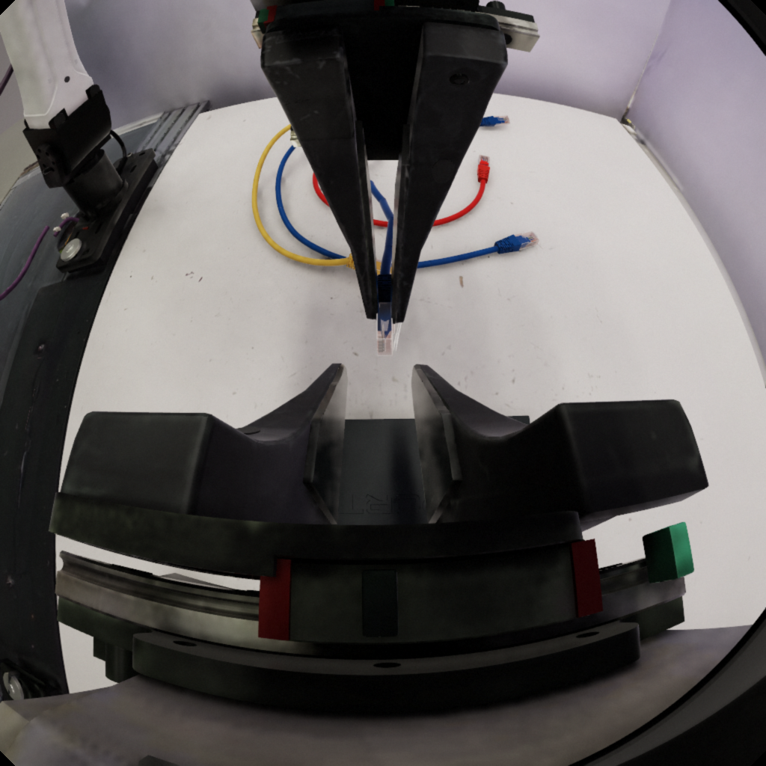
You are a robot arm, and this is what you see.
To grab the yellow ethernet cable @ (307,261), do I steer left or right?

Left.

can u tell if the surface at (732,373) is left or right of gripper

Right.

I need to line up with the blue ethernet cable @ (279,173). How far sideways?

Left by 3.8 inches.

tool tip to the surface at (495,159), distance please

13.5 inches.

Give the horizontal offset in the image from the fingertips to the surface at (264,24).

Left by 1.1 inches.

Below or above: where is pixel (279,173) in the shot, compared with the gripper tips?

Above.

